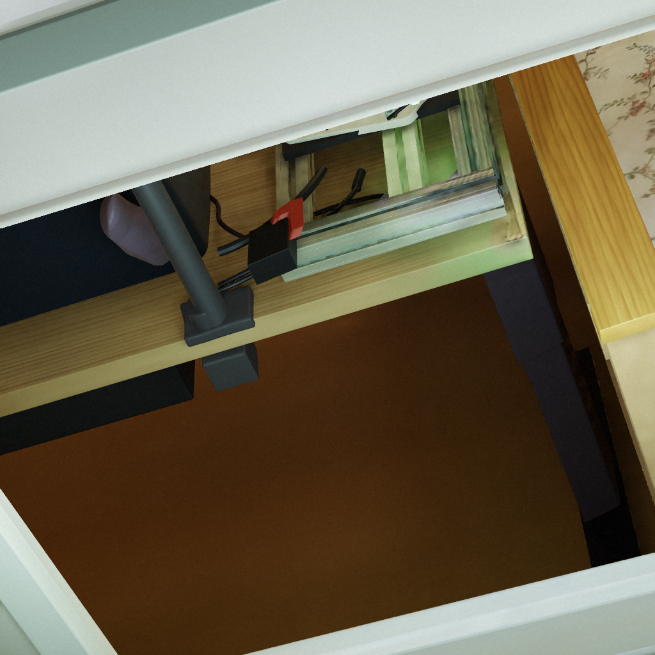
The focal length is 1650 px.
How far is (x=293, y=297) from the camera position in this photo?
1.72 m

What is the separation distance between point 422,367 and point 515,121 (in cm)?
67.0

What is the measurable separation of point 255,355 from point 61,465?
118.3 centimetres

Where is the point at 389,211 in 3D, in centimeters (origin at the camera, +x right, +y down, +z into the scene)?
(6.4, -12.1, 172.3)

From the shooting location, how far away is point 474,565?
2383mm

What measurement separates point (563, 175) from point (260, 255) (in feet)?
1.14

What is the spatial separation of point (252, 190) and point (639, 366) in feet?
2.16

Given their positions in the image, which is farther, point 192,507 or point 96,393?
point 192,507

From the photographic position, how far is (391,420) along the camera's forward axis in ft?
8.77

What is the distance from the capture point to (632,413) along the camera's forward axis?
1.41m

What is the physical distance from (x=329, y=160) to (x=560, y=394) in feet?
1.56

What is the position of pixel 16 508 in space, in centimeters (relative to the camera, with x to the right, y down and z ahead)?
(-53.1, 31.0, 282.8)

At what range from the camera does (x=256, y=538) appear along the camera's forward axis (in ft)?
8.45

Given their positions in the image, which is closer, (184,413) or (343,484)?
(343,484)

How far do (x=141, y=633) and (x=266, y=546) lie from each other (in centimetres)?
23.1

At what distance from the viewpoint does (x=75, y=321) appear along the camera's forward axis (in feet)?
5.99

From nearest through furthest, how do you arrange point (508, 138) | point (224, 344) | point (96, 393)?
point (224, 344), point (96, 393), point (508, 138)

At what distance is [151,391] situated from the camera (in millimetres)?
1908

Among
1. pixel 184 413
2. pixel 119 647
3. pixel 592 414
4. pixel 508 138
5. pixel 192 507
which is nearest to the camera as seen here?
pixel 592 414

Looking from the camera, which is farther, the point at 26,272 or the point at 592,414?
the point at 592,414

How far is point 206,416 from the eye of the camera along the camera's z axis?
283.9cm

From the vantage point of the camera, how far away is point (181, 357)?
1746 mm

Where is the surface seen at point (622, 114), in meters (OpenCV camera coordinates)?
(0.309, -0.224, 1.734)
